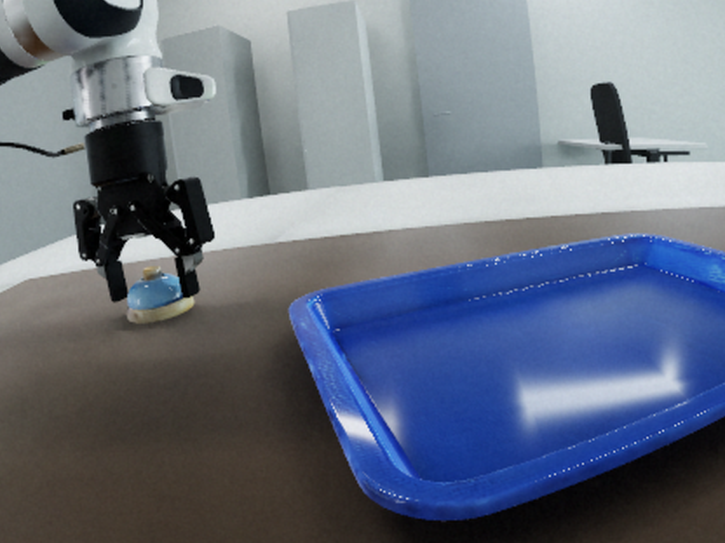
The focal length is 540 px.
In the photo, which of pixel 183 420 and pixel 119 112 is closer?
pixel 183 420

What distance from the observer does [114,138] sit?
1.346 feet

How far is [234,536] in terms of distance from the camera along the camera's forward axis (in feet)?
0.588

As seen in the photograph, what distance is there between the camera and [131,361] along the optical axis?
37.2cm

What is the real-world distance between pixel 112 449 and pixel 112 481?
32mm

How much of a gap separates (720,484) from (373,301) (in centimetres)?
26.8

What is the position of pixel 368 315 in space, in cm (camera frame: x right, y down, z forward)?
(0.4, 3.2, 38.4)

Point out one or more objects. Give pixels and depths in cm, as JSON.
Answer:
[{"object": "light blue domed disc", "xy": [155, 298], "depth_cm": 45.9}, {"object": "blue tray", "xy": [434, 383], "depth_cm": 27.6}]

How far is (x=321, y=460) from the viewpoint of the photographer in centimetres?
22.4

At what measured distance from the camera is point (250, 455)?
9.24 inches

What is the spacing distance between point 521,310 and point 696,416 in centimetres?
20.1

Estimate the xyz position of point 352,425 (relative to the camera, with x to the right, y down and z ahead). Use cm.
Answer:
(-0.4, 5.9, 20.0)

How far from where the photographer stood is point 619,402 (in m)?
0.226

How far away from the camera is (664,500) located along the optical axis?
16.0cm

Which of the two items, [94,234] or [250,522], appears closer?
[250,522]

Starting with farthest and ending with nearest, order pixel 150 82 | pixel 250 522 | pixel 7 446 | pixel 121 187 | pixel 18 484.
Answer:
pixel 121 187
pixel 150 82
pixel 7 446
pixel 18 484
pixel 250 522

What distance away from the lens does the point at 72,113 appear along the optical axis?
0.415 m

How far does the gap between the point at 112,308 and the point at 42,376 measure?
0.570ft
